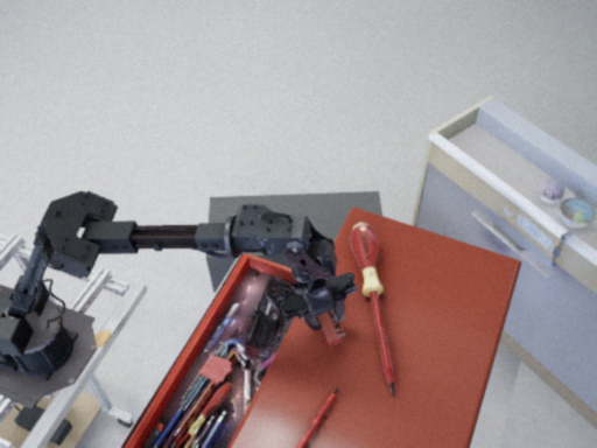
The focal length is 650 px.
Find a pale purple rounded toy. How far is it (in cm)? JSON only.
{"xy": [553, 195], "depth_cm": 163.4}
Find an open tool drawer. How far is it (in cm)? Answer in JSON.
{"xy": [134, 439], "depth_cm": 95.9}
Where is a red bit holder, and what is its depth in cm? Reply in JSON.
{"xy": [325, 328], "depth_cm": 84.0}
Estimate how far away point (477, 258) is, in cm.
94.6
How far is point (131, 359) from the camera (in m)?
1.964
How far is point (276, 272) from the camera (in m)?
1.166
